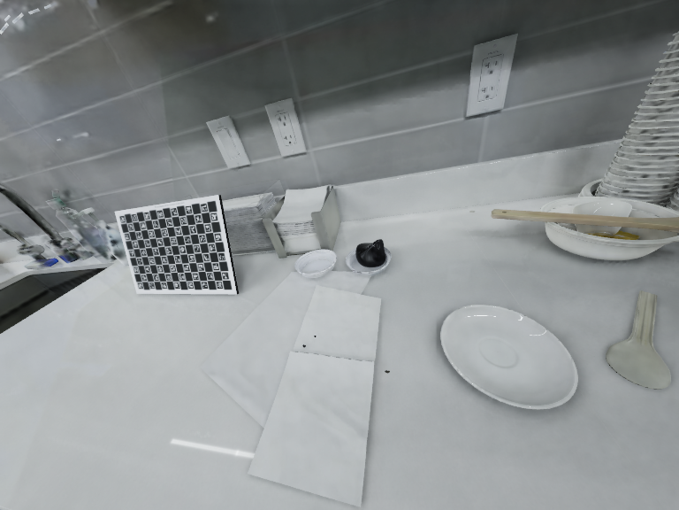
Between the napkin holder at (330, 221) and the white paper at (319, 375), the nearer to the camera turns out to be the white paper.
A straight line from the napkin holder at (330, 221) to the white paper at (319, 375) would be 13 inches long.
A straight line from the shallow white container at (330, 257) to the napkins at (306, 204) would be 6 inches long.
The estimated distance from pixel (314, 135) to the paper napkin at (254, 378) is 21 inches.
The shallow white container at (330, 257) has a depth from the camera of 19 inches.
